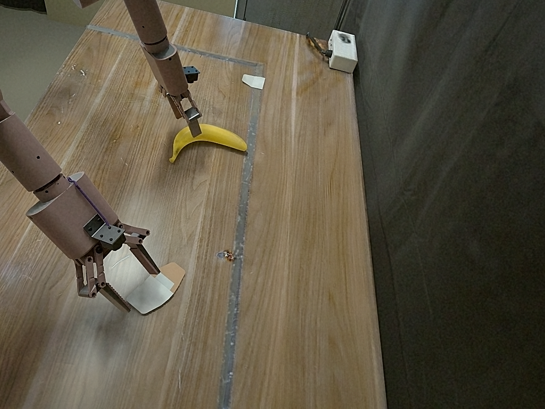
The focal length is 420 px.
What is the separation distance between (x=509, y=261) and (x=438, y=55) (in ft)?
1.452

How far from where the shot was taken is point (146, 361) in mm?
628

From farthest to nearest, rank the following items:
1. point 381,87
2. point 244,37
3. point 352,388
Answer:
1. point 244,37
2. point 381,87
3. point 352,388

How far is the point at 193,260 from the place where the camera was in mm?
747

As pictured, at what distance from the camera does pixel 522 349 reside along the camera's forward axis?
0.483m

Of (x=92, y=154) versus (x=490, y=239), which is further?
(x=92, y=154)

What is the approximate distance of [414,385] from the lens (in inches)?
27.65

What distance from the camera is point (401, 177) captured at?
33.87 inches

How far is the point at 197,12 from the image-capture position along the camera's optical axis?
1.254 m

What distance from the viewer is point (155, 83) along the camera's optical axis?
1017 mm

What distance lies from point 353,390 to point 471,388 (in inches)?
7.05

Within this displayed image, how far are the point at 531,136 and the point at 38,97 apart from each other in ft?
7.298

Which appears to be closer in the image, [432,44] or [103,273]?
[103,273]

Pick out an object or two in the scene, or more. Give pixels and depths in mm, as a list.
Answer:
- yellow banana [215, 135]: 911 mm

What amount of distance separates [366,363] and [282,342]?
145 millimetres

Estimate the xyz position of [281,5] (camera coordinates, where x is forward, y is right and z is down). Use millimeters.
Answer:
(2451, 51, -1159)

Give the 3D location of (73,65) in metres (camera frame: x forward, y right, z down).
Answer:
(0.995, -0.471, -0.328)

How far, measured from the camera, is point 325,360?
27.00 inches
